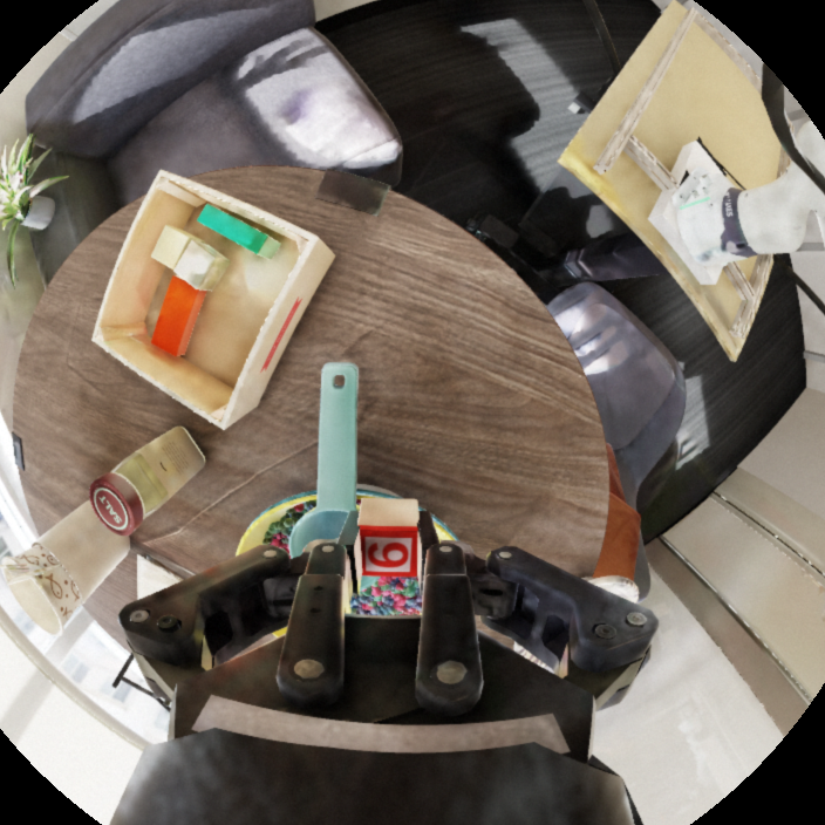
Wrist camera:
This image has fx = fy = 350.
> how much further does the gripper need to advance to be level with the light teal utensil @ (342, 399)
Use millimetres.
52 millimeters ahead.
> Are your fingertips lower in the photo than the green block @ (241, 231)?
Yes.
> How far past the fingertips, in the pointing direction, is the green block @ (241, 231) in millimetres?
Roughly 59 millimeters ahead of the tips.
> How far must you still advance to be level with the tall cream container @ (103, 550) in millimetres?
Roughly 88 millimeters ahead of the tips.
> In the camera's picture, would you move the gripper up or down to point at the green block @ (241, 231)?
It's up.
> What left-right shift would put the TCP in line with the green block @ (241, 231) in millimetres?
99 millimeters to the left, approximately.
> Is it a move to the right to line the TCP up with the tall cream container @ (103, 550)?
No.
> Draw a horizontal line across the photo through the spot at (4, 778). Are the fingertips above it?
Yes.
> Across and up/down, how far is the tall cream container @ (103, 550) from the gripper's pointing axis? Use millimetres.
Aligning the claw with the tall cream container @ (103, 550) in the tool frame takes 293 millimeters to the left and 96 millimeters down.
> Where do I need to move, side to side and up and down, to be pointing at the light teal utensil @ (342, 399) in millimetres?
I'd say 27 millimeters to the left and 56 millimeters up.
